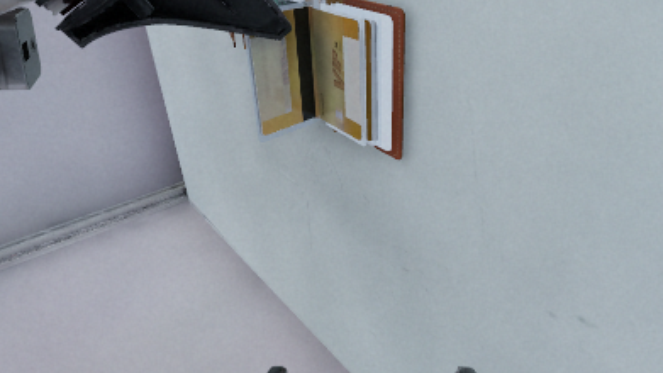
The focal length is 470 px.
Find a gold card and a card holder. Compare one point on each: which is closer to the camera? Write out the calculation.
Gold card: pixel (333, 92), depth: about 34.3 cm
Card holder: pixel (385, 75), depth: about 30.4 cm
Comparison: 30.4 < 34.3
Closer: card holder
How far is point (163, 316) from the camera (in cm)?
64.7
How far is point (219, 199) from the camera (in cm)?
71.5
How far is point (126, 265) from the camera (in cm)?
75.2
